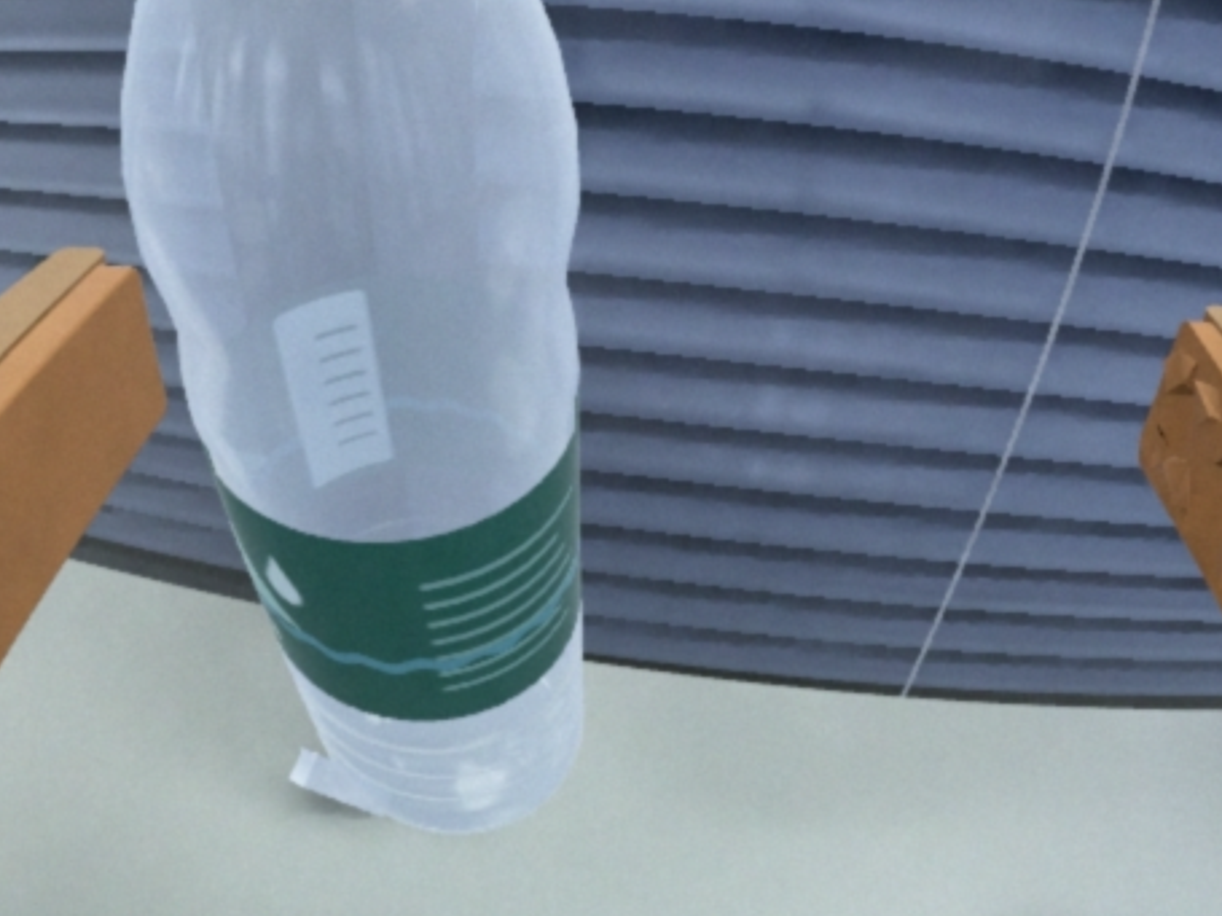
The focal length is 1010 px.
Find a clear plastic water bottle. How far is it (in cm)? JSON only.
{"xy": [404, 441], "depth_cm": 12.6}
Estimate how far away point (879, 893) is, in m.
0.202
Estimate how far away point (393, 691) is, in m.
0.161
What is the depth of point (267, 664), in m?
0.240
